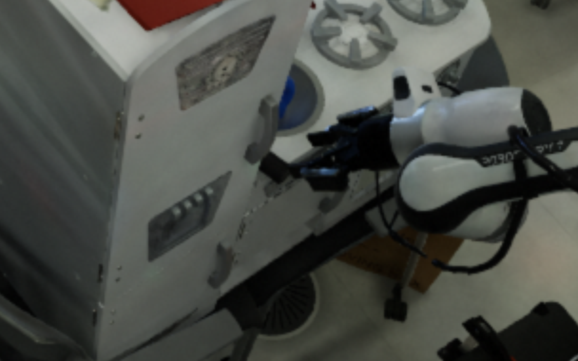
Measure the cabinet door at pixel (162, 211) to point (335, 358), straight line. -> My estimate is 1.11 metres.
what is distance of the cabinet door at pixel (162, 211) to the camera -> Depth: 1.26 metres.
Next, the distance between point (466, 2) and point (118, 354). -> Close to 0.79 metres.
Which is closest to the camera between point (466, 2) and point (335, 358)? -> Point (466, 2), it seems.
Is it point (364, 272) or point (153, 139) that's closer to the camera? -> Point (153, 139) is closest.
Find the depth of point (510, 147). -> It's roughly 1.07 metres from the lens.
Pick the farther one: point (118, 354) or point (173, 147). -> Point (118, 354) is more distant.
